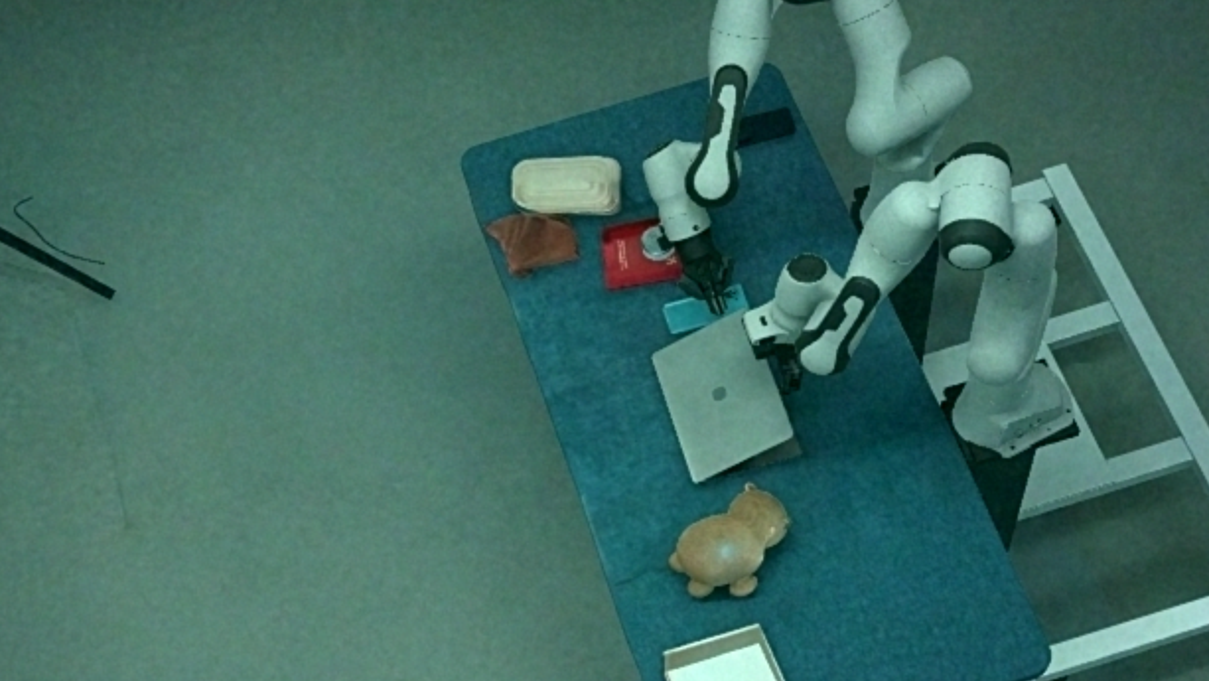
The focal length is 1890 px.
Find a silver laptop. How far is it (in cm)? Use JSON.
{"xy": [732, 423], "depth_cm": 360.9}
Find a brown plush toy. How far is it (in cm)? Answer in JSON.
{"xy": [709, 545], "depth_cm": 343.1}
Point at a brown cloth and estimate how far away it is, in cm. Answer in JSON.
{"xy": [527, 237], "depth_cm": 391.0}
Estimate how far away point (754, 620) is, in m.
3.48
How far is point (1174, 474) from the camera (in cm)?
430.7
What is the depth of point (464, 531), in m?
4.45
